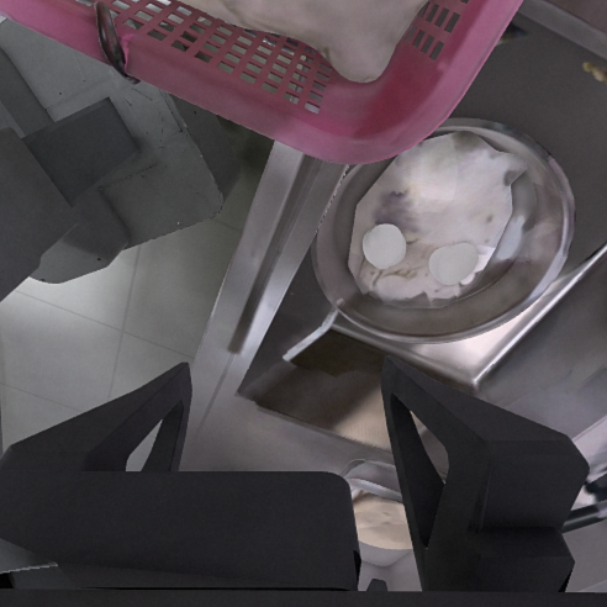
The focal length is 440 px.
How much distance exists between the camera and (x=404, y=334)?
699 millimetres

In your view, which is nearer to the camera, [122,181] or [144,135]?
[144,135]

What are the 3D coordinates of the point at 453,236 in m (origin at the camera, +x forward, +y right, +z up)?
(0.627, 0.208, 0.093)

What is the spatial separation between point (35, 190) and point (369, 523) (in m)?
0.715

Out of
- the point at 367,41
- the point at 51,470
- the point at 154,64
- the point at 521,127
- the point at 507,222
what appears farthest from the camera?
the point at 507,222

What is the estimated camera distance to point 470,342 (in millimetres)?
767

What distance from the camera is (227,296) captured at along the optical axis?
1.610 feet

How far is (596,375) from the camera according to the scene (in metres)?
0.578

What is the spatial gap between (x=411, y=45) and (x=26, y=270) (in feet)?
1.905

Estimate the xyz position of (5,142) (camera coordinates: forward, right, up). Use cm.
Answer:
(62.0, -42.6, 22.9)

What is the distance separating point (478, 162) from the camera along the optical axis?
57.0 cm

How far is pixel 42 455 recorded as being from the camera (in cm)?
8.4

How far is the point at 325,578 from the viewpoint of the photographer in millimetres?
65

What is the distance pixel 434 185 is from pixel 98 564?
59.1 cm

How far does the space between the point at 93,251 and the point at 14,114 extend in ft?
0.970

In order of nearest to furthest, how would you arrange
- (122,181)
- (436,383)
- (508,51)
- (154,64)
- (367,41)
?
(436,383) < (154,64) < (367,41) < (508,51) < (122,181)

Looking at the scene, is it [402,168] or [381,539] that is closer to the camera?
[402,168]

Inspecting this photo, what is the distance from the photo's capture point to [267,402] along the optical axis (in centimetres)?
60.7

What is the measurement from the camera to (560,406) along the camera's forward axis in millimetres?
611

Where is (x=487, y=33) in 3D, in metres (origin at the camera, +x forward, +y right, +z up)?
(0.181, 0.073, 0.106)

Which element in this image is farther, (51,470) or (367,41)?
(367,41)

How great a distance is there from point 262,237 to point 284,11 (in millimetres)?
224

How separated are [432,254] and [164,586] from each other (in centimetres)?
62.5
